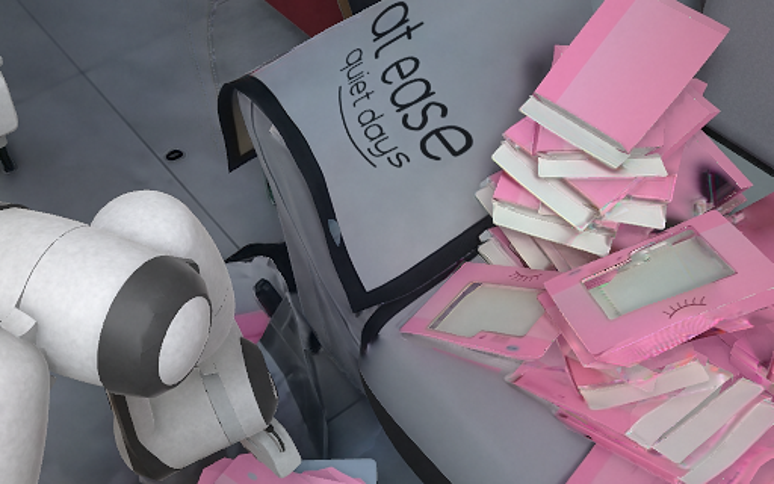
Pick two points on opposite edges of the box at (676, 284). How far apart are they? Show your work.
Physical span: about 23.8 cm
Edges: (573, 330), (757, 248)
Span in pixels = sqrt((757 - 573)^2 + (330 - 248)^2) = 201 px
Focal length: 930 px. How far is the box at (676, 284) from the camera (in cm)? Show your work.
Distance from the camera = focal length * physical span / span in pixels = 930 * 23.8 / 201 = 110.1 cm
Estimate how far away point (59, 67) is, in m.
2.366
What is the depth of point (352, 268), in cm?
125.1
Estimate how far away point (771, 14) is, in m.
1.261
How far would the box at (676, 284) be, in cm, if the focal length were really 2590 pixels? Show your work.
Distance from the camera = focal length * physical span / span in pixels = 2590 * 23.8 / 201 = 306.7 cm
